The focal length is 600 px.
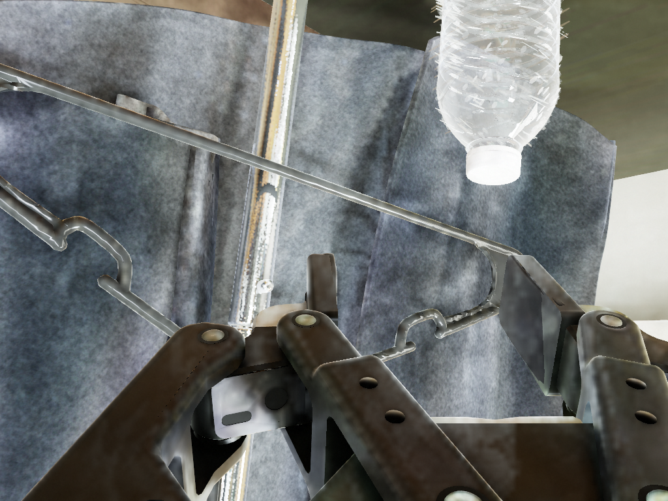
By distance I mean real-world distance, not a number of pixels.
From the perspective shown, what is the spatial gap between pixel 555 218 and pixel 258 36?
30.6 cm

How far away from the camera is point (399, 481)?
0.07 metres

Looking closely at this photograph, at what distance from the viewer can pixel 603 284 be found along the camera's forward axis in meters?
0.97

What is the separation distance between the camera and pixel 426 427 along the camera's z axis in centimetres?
8.5

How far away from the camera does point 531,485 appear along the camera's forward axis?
0.08 metres

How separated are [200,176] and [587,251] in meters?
0.36

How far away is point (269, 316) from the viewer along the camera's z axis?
0.440ft

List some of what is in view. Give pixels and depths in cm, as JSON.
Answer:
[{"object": "hanger", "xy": [499, 261], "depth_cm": 44.8}, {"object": "water bottle", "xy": [483, 84], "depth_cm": 30.0}]

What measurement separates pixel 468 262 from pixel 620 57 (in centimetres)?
25.0

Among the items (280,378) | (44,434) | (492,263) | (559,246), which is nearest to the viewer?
(280,378)

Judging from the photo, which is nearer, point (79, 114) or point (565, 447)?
point (565, 447)

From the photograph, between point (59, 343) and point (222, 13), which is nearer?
point (59, 343)

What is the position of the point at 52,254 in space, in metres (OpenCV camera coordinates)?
(-0.153, 0.002, 0.324)

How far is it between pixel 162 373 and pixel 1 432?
9.90 inches

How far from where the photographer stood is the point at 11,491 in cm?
29.8

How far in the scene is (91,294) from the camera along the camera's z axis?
0.33 meters

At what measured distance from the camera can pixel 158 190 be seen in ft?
1.20

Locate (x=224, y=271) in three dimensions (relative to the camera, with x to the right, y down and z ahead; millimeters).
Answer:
(-86, 16, 468)
